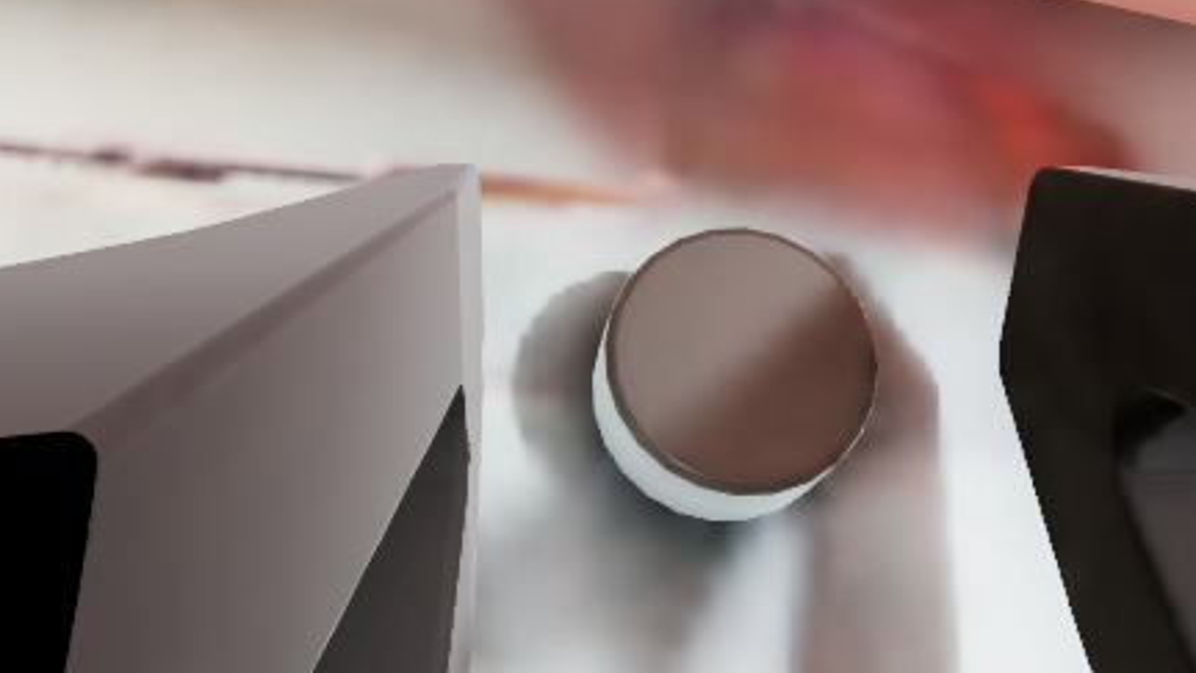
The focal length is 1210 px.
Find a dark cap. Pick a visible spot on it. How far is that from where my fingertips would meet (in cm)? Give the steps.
Where the fingertips would meet: at (747, 265), depth ≈ 7.4 cm
Dark cap: at (746, 333), depth ≈ 7.4 cm
Forward = object depth − fingertip depth = 7.4 − 7.4 = 0.0 cm
Right of the fingertips ≈ 0.0 cm
Down from the fingertips ≈ 0.4 cm
Distance = √(forward² + right² + down²) = √(0.0² + 0.0² + 0.4²) = 0.4 cm
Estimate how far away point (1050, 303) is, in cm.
6.8
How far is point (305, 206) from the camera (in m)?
0.046
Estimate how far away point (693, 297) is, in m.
0.075
